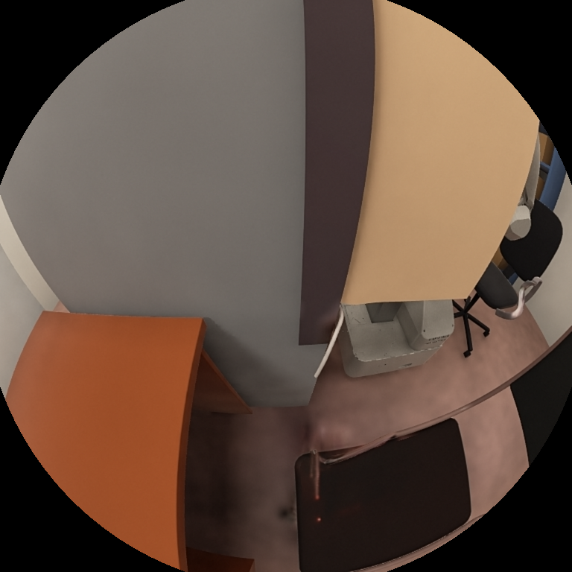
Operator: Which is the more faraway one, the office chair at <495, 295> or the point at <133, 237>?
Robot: the office chair at <495, 295>
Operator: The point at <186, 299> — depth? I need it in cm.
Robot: roughly 32.2 cm
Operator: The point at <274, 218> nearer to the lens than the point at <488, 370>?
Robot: yes
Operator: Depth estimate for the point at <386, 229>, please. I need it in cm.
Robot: roughly 27.5 cm
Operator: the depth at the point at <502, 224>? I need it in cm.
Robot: roughly 23.7 cm
